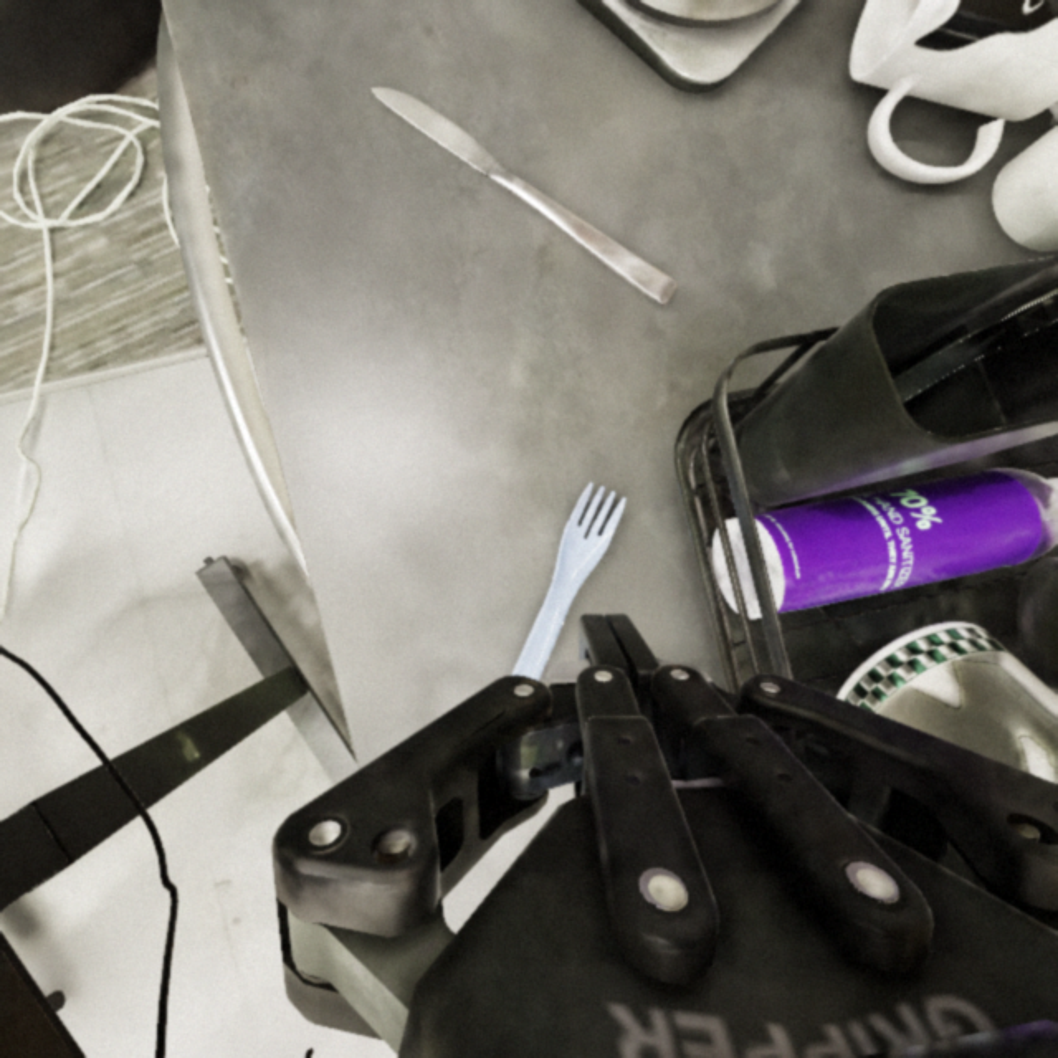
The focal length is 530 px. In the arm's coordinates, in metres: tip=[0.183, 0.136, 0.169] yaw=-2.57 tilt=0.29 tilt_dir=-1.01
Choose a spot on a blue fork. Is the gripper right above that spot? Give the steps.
Blue fork: at (566, 572)
Spot straight below the gripper: (552, 605)
Offset right in the image ≈ 0.008 m
Offset up in the image ≈ 0.018 m
Image right, in the arm's axes = (cos(yaw), sin(yaw)) = (cos(-2.57), sin(-2.57)) = (-0.841, -0.541)
Image up, in the arm's axes = (-sin(yaw), cos(yaw)) = (0.541, -0.841)
Move = offset right · image right + offset up · image up = 0.008 · (-0.841, -0.541) + 0.018 · (0.541, -0.841) = (0.003, -0.019) m
Goal = tip + move = (0.183, 0.136) + (0.003, -0.019) = (0.186, 0.117) m
Distance to move = √(0.003² + (-0.019)²) = 0.019 m
Lined up (within 0.02 m)? 0.019 < 0.02, so yes
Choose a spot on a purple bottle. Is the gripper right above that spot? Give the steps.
Purple bottle: at (976, 518)
Spot straight below the gripper: (552, 605)
Offset right in the image ≈ 0.177 m
Offset up in the image ≈ 0.046 m
Image right, in the arm's axes = (cos(yaw), sin(yaw)) = (cos(-2.57), sin(-2.57)) = (-0.841, -0.541)
Image up, in the arm's axes = (-sin(yaw), cos(yaw)) = (0.541, -0.841)
Move = offset right · image right + offset up · image up = 0.177 · (-0.841, -0.541) + 0.046 · (0.541, -0.841) = (-0.124, -0.134) m
Goal = tip + move = (0.183, 0.136) + (-0.124, -0.134) = (0.059, 0.002) m
Distance to move = √((-0.124)² + (-0.134)²) = 0.183 m
Lined up (within 0.02 m)? 0.183 ≥ 0.02, so no
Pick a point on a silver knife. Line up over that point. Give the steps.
Silver knife: at (657, 281)
Spot straight below the gripper: (552, 605)
Offset right in the image ≈ 0.063 m
Offset up in the image ≈ 0.195 m
Image right, in the arm's axes = (cos(yaw), sin(yaw)) = (cos(-2.57), sin(-2.57)) = (-0.841, -0.541)
Image up, in the arm's axes = (-sin(yaw), cos(yaw)) = (0.541, -0.841)
Move = offset right · image right + offset up · image up = 0.063 · (-0.841, -0.541) + 0.195 · (0.541, -0.841) = (0.053, -0.198) m
Goal = tip + move = (0.183, 0.136) + (0.053, -0.198) = (0.236, -0.062) m
Distance to move = √(0.053² + (-0.198)²) = 0.205 m
Lined up before the move (within 0.02 m)? 0.205 ≥ 0.02, so no
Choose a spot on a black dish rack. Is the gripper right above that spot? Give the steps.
Black dish rack: at (744, 501)
Spot straight below the gripper: (552, 605)
Offset right in the image ≈ 0.057 m
Offset up in the image ≈ 0.048 m
Image right, in the arm's axes = (cos(yaw), sin(yaw)) = (cos(-2.57), sin(-2.57)) = (-0.841, -0.541)
Image up, in the arm's axes = (-sin(yaw), cos(yaw)) = (0.541, -0.841)
Move = offset right · image right + offset up · image up = 0.057 · (-0.841, -0.541) + 0.048 · (0.541, -0.841) = (-0.022, -0.071) m
Goal = tip + move = (0.183, 0.136) + (-0.022, -0.071) = (0.161, 0.065) m
Distance to move = √((-0.022)² + (-0.071)²) = 0.074 m
Lined up (within 0.02 m)? 0.074 ≥ 0.02, so no
